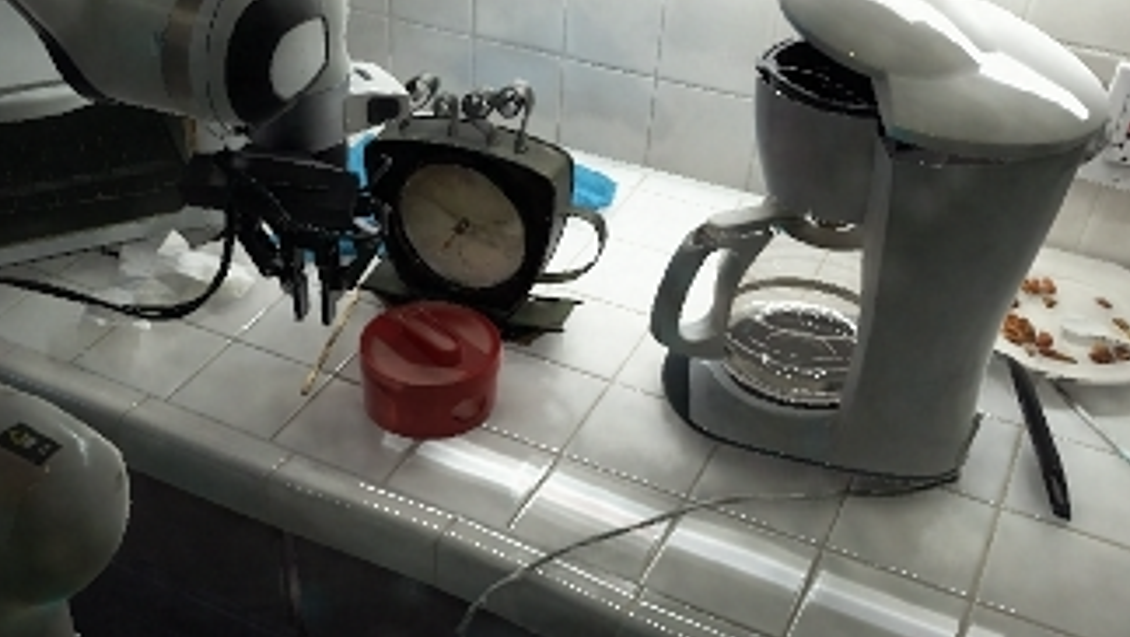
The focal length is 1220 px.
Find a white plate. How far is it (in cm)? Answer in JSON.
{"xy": [1096, 274], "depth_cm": 117.8}
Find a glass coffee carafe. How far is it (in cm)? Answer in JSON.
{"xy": [781, 253], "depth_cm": 93.1}
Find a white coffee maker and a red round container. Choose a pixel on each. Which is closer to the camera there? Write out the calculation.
White coffee maker: at (946, 236), depth ~ 81.4 cm
Red round container: at (418, 376), depth ~ 100.7 cm
Compare the depths: 81.4 < 100.7
Answer: white coffee maker
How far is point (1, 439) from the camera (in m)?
0.60
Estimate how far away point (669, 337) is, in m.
0.98
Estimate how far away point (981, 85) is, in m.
0.80
